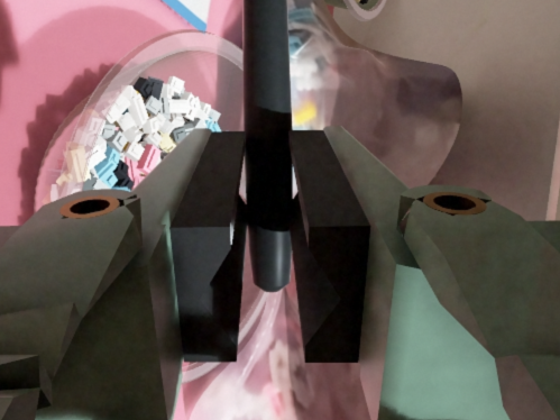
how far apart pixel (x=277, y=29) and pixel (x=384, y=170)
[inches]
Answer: 1.8 in
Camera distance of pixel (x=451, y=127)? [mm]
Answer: 347 mm
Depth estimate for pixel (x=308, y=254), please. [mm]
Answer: 80 mm
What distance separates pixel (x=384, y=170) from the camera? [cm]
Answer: 7.2 cm
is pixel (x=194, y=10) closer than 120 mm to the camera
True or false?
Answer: false
